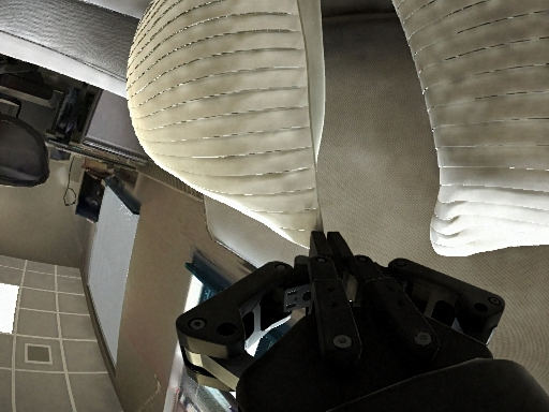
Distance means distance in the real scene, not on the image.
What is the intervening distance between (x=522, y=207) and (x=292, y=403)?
151 mm

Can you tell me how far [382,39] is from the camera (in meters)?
0.26

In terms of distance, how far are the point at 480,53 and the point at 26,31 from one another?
65.6cm

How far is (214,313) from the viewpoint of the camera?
8.5 centimetres

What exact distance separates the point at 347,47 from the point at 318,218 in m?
0.24

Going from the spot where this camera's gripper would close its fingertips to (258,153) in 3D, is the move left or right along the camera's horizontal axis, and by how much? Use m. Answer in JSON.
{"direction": "left", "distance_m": 0.040}

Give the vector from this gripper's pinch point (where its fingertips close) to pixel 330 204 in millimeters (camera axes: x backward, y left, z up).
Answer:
(-183, -42, 27)

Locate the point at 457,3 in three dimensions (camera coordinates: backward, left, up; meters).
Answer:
(-0.097, -0.097, 0.108)

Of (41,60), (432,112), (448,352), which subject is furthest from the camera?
(41,60)

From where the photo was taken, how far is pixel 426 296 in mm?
112

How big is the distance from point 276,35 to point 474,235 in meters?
0.19

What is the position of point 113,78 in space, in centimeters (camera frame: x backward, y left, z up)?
(-47.1, 33.8, 26.6)

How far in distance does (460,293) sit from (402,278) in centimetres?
2.8

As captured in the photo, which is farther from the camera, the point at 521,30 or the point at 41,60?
the point at 41,60

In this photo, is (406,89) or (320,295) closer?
(320,295)

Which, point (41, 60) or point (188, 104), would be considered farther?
point (41, 60)

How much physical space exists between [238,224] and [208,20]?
0.43m

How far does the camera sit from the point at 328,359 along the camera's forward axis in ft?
0.21

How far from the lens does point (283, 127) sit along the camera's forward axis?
6.16 inches

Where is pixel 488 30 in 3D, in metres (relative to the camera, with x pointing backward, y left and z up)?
(-0.088, -0.105, 0.086)

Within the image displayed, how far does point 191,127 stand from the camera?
0.575ft

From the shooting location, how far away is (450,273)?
0.25m

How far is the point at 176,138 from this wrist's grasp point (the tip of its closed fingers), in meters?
0.13

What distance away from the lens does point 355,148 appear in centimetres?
30.6

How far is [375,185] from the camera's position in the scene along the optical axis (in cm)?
29.7

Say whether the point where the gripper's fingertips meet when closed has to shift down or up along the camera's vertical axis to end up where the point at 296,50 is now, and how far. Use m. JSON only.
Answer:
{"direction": "up", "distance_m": 0.117}

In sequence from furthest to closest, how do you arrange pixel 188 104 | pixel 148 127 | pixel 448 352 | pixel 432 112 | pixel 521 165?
1. pixel 148 127
2. pixel 188 104
3. pixel 432 112
4. pixel 521 165
5. pixel 448 352
